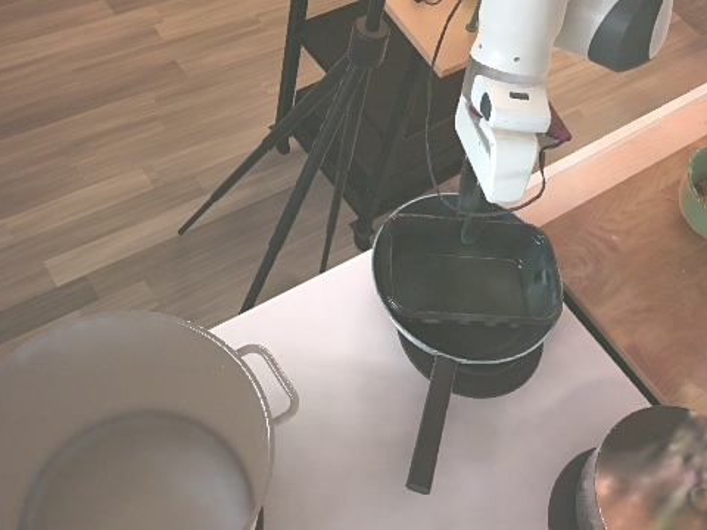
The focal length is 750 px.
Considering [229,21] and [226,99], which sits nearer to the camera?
[226,99]

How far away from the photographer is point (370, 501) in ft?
2.68

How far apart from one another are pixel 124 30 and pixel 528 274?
1.86 m

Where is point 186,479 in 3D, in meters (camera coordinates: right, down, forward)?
(-0.171, 0.220, 0.780)

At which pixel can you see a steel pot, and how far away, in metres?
(584, 513), 0.799 metres

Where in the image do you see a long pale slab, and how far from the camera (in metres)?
[634,128], 1.238 metres

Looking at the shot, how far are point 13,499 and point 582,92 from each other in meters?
2.33

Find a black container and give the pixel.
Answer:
(492, 265)

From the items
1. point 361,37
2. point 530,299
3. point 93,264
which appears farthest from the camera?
point 93,264

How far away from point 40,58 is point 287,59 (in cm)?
84.7

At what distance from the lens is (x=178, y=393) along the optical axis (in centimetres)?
76.0

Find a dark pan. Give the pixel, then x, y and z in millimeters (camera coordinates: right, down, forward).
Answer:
(485,337), at (163, 90, 924)

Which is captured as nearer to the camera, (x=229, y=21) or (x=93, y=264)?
(x=93, y=264)

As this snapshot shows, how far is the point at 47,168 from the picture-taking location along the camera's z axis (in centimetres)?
206.6

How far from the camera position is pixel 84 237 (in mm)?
1973

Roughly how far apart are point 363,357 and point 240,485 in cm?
21.1

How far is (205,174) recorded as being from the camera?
2141mm

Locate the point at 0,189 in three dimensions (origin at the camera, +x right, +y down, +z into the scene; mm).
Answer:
(-924, -199, 2009)

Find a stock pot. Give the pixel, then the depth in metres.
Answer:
[181,463], 0.787 metres

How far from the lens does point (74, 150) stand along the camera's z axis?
211.1 centimetres

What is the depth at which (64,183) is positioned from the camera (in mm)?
2050

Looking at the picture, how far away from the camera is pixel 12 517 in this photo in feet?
2.31
